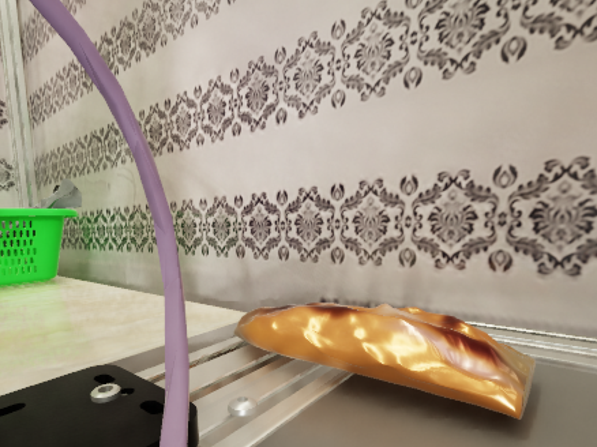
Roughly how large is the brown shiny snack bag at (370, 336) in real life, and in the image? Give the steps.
True size ≈ 12.7 cm
Edges: (260, 306), (532, 380)
Size in the image = sqrt((532 - 260)^2 + (380 - 306)^2) = 282 px
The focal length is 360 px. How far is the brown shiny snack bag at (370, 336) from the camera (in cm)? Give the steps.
Depth = focal length * true size / size in the image = 360 * 12.7 / 282 = 16.2 cm
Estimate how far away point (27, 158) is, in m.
0.77
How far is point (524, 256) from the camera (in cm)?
22.9
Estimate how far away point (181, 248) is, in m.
0.47
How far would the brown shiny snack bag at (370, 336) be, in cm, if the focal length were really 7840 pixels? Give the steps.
Depth = focal length * true size / size in the image = 7840 * 12.7 / 282 = 353.1 cm
